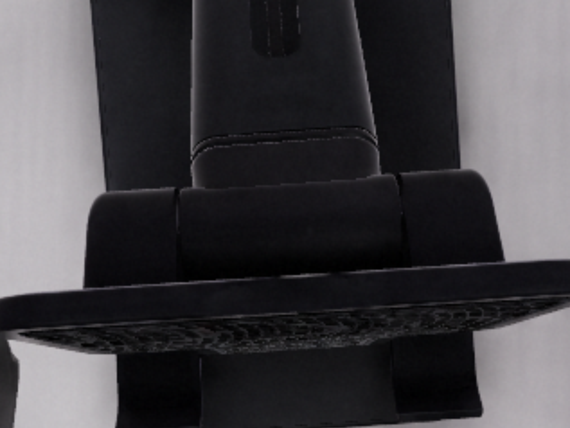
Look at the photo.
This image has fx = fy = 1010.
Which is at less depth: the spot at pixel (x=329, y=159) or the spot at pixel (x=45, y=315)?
The spot at pixel (x=45, y=315).
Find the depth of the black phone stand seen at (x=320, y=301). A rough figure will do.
11 centimetres.
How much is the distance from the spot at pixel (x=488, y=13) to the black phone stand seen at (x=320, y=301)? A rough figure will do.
12 centimetres.
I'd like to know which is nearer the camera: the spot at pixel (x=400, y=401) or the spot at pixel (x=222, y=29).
The spot at pixel (x=222, y=29).
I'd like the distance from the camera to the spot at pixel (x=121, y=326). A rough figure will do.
11 centimetres.
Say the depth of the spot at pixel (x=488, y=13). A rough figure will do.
21 centimetres.
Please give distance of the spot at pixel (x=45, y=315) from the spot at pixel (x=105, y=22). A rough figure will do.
10 centimetres.
